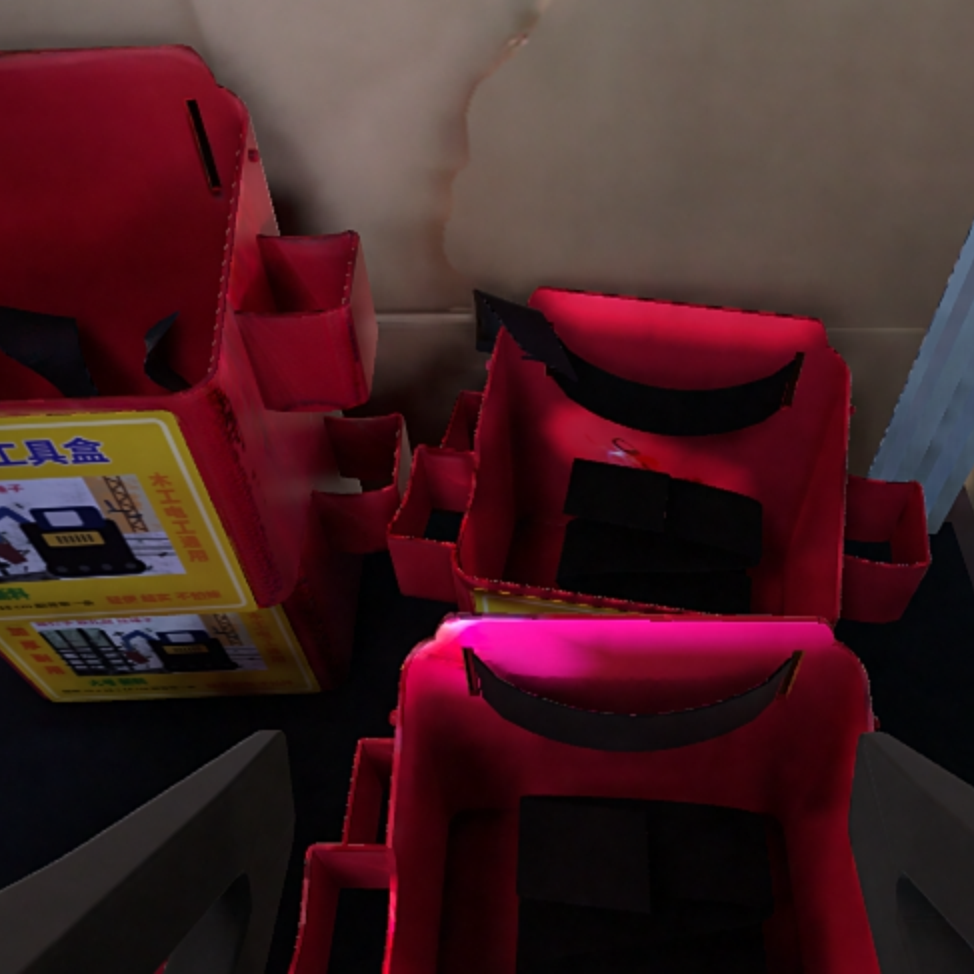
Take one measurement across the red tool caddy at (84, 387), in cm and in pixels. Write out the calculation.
Actual size ≈ 19.9 cm
Opposite edges: (74, 48), (91, 619)
Size in pixels = √((91 - 74)² + (619 - 48)²) = 571 px
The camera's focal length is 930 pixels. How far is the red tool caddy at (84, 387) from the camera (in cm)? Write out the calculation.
Depth = focal length · actual size / size in pixels = 930 · 19.9 / 571 = 32.4 cm
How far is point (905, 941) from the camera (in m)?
0.090
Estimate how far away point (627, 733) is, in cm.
31.5
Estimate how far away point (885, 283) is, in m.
0.396
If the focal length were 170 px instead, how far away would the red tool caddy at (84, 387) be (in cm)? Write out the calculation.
Depth = focal length · actual size / size in pixels = 170 · 19.9 / 571 = 5.9 cm
